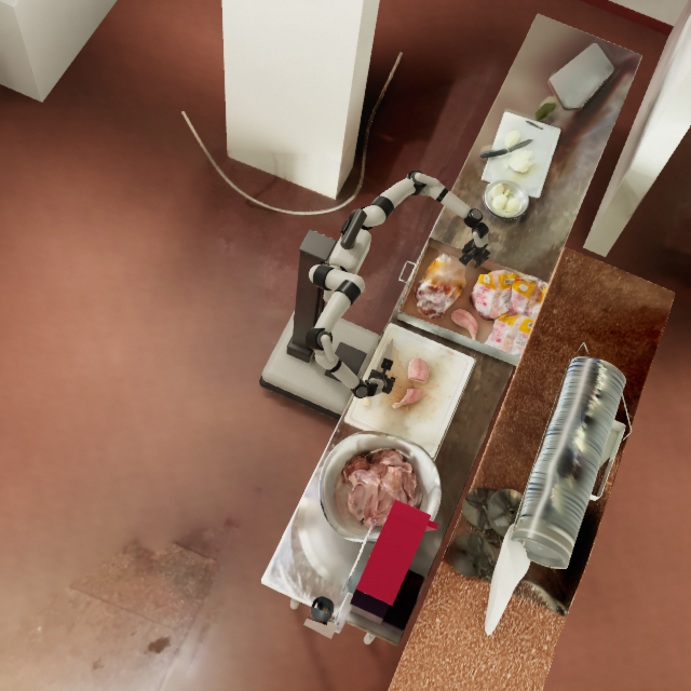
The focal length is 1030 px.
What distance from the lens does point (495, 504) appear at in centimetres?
389.2

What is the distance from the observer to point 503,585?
3638mm

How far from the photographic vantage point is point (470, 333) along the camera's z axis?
4.498 metres

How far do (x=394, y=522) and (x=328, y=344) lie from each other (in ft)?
2.348

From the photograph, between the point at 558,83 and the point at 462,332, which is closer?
the point at 462,332

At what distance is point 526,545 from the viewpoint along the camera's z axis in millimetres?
3706

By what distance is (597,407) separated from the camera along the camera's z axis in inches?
149.93

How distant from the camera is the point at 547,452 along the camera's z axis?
3757 mm

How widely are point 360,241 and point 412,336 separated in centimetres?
56.7

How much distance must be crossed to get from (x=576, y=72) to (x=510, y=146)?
1.965 feet

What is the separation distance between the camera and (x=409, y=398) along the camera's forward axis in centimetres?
431.8

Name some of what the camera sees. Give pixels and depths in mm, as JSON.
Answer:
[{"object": "large silver metal bowl", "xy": [334, 500], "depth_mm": 4125}, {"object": "large grey metal tray", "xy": [447, 327], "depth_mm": 4505}]

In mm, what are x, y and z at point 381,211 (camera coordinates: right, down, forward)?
(144, -536, 4089)

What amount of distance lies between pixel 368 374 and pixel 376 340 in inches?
33.25

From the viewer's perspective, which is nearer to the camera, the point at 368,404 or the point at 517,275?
the point at 368,404

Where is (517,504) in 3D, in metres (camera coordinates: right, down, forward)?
(0.658, 0.608, 3.916)

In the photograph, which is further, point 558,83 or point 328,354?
point 558,83

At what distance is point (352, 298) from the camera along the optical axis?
3.984 metres
